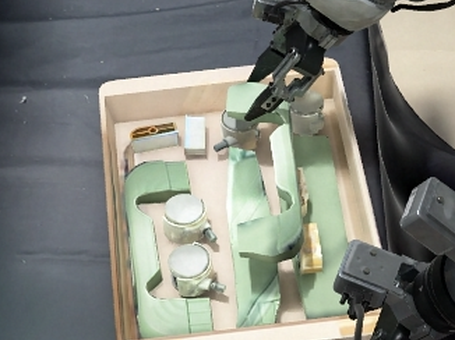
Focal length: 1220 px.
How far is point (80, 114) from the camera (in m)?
1.497
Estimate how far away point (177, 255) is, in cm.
129.5
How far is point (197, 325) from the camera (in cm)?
125.6
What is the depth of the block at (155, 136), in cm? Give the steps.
Actual size ≈ 5.6 cm
Opposite edges: (131, 141), (178, 132)
Size in pixels = √((178 − 131)² + (141 − 132)²) = 48 px
Depth = focal length × actual size ÷ size in pixels = 1220 × 5.6 ÷ 48 = 142.3 cm
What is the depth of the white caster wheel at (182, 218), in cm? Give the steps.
Actual size ≈ 4.9 cm
Opposite edges: (163, 220), (207, 217)
Size in pixels = √((207 − 163)² + (220 − 217)²) = 44 px
Depth = focal length × actual size ÷ size in pixels = 1220 × 4.9 ÷ 44 = 135.9 cm
